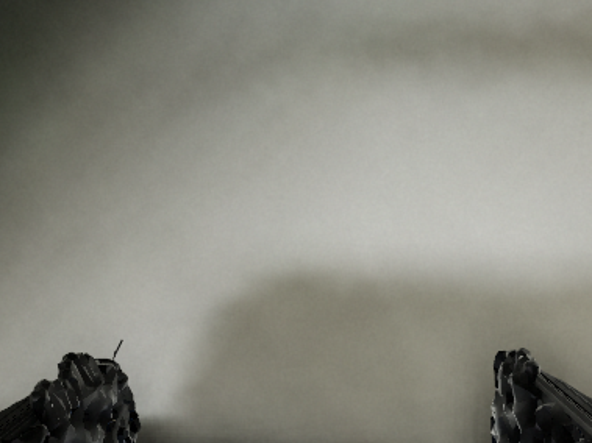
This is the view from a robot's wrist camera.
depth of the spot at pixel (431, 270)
10.6 cm

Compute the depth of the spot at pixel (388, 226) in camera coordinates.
11.1 cm

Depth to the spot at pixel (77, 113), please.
12.7 cm

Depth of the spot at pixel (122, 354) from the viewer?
10.1 cm

